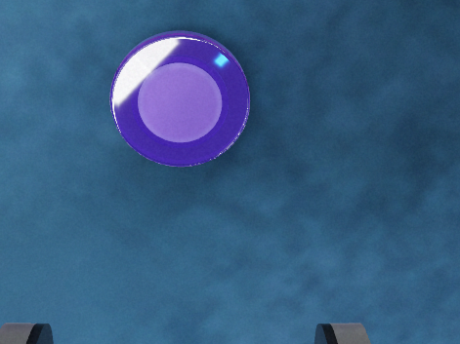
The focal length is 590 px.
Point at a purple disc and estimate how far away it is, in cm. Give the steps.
Position in the image: (168, 74)
Opposite edges: (131, 49), (229, 148)
Apparent size = √((229 - 131)² + (148 - 49)²) = 139 px
True size ≈ 3.0 cm
Depth = focal length · true size / apparent size = 590 · 3.0 / 139 = 12.7 cm
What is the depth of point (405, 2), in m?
0.123
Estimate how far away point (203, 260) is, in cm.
14.7
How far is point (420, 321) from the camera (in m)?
0.154
